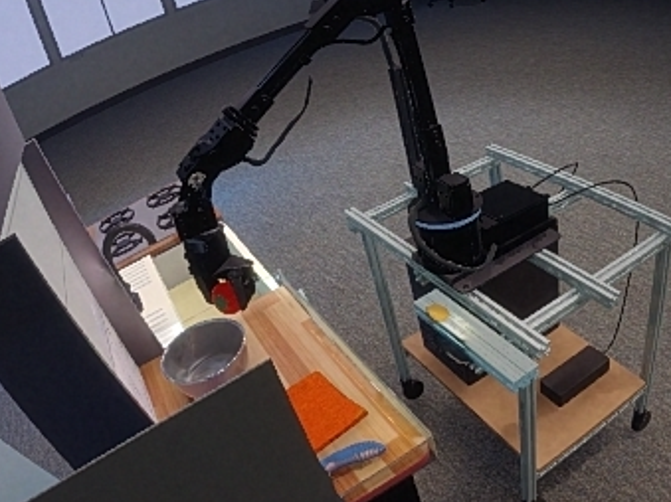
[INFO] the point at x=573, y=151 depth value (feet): 7
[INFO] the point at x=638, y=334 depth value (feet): 4
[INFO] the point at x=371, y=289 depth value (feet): 5
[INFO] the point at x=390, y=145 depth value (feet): 8
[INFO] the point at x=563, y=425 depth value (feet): 3
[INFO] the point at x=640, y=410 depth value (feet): 3
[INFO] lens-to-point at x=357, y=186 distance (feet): 7
